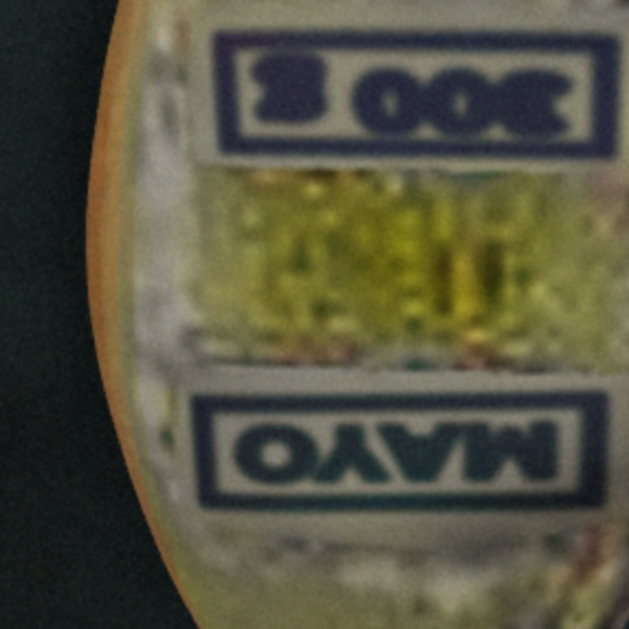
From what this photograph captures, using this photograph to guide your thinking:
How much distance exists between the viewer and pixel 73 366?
179mm

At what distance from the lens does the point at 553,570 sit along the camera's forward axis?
13.6cm

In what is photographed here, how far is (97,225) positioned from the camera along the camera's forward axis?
137 mm

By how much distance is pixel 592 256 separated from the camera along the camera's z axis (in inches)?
4.90

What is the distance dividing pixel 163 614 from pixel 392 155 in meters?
0.100

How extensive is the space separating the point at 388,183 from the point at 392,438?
28 millimetres

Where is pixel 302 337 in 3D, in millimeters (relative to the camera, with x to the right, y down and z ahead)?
(-1, 2, 129)

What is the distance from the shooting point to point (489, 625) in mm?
136

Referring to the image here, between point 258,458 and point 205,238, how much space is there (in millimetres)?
25

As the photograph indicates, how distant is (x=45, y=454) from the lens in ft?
0.606

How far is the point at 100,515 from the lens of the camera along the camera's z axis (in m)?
0.188

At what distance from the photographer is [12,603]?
0.195 meters

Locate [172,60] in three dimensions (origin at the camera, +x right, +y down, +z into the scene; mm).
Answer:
(-14, -25, 122)
